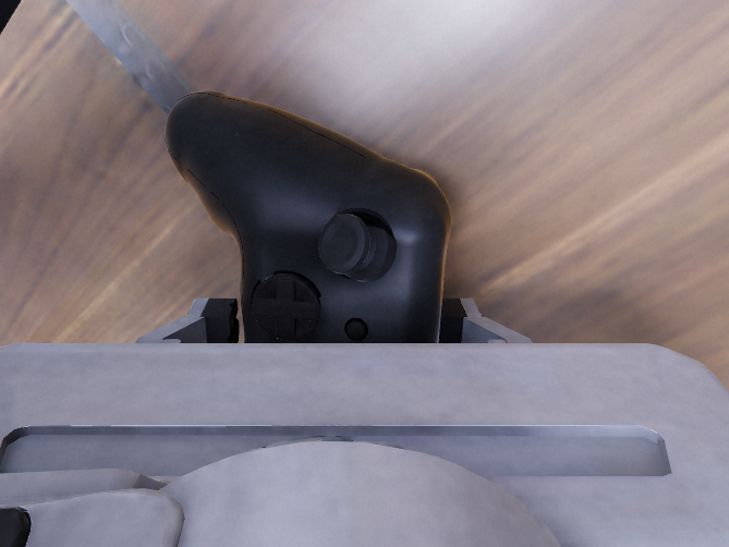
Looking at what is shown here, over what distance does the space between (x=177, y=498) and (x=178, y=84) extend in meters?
0.194

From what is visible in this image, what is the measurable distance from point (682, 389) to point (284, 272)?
0.368ft

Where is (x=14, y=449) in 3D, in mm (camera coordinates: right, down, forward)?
(-77, 38, 128)

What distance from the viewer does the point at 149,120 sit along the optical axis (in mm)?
250

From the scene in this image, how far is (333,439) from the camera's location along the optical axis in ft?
0.368

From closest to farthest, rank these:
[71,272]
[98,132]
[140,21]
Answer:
[140,21]
[98,132]
[71,272]

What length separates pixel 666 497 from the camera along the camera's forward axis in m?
0.119

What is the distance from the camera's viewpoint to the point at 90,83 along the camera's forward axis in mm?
249

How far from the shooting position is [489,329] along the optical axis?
19.4 cm

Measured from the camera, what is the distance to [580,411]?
14.3 centimetres

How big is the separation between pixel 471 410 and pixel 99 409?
0.285 feet

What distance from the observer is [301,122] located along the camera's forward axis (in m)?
0.187

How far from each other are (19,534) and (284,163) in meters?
0.119

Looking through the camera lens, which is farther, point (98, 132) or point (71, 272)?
point (71, 272)

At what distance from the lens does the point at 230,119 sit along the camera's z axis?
0.183 meters

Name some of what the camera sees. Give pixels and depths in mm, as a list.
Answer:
- black controller (257, 173): 177 mm

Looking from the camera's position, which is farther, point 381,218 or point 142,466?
point 381,218

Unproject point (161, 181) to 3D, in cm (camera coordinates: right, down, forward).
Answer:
(-9.0, -4.1, 26.0)
